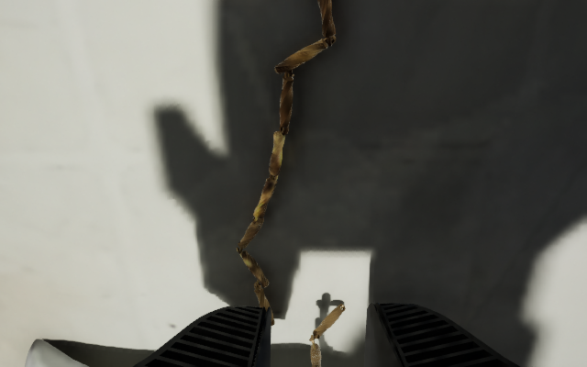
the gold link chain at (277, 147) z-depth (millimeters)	134
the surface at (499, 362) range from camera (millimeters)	114
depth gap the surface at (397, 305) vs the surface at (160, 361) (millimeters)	22
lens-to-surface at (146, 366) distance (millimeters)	112
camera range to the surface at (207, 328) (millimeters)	127
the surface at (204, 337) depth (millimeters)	123
